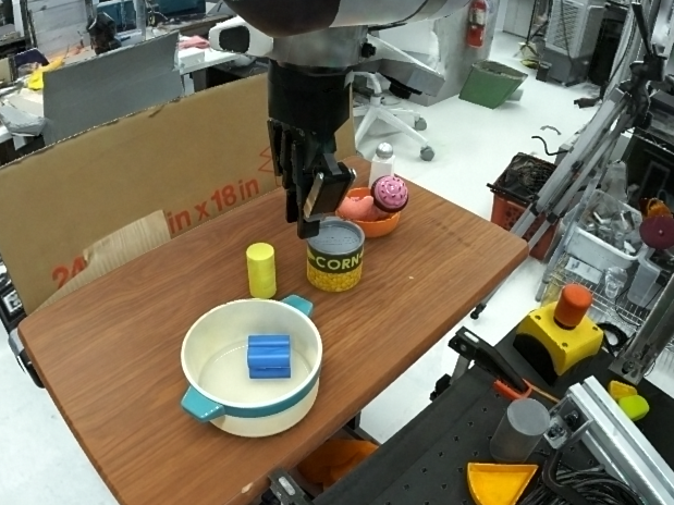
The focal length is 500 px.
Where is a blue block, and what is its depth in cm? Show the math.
Location: (271, 350)
Edges: (247, 356), (290, 356)
Span in pixels = 290 - 247 = 43 px
Physical span ≈ 4.0 cm
Distance = focal length · physical span / span in pixels = 500 · 4.0 / 43 = 46.5 cm
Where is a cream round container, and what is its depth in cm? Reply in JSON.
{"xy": [239, 401], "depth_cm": 45.1}
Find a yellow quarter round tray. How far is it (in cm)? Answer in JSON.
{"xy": [497, 495], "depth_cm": 42.8}
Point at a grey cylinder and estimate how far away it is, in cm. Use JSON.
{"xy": [524, 417], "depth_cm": 43.3}
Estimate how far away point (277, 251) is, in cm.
62.7
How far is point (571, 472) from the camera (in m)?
0.42
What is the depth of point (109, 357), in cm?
47.4
